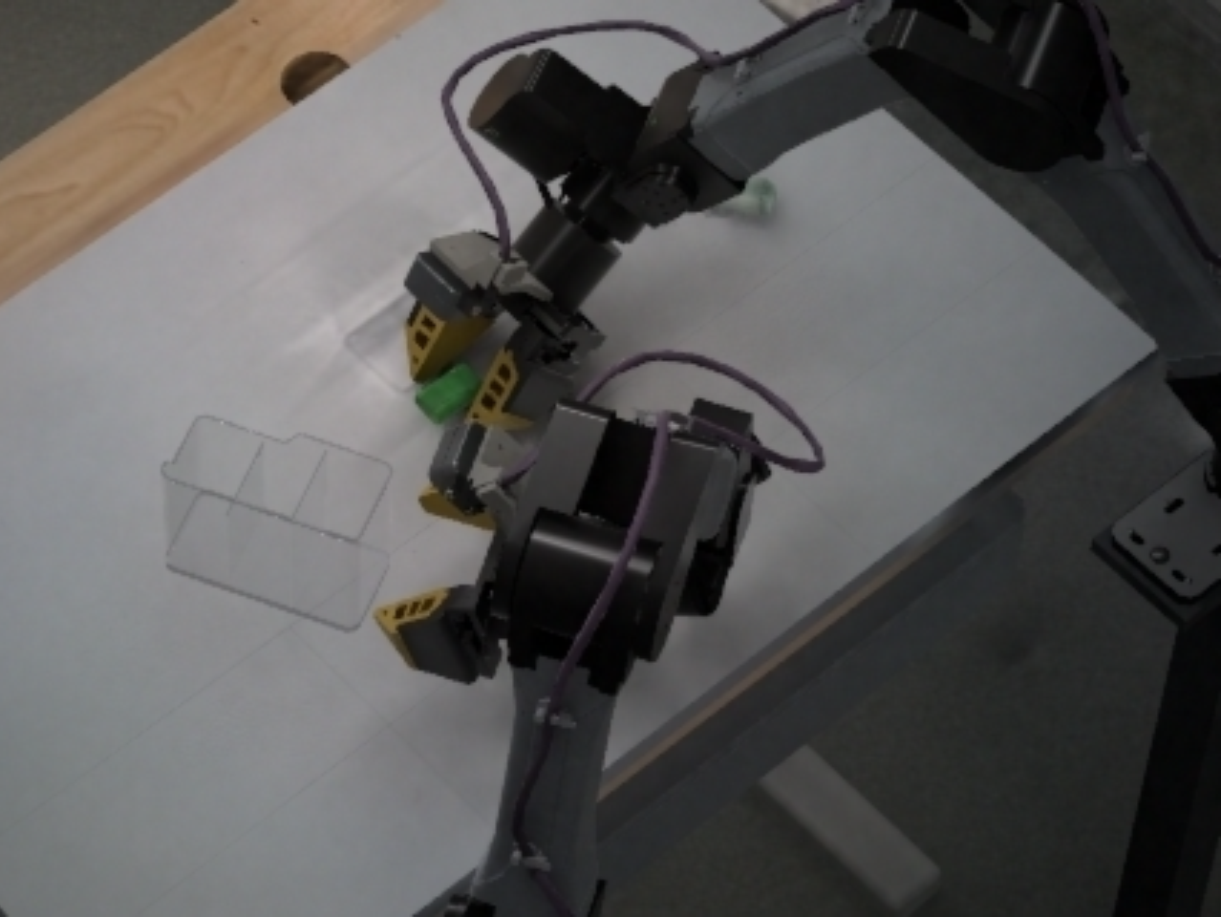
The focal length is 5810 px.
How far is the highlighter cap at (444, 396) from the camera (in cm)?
375.4
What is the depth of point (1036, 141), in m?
3.310
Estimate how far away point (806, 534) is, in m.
3.546
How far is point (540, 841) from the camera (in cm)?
316.3
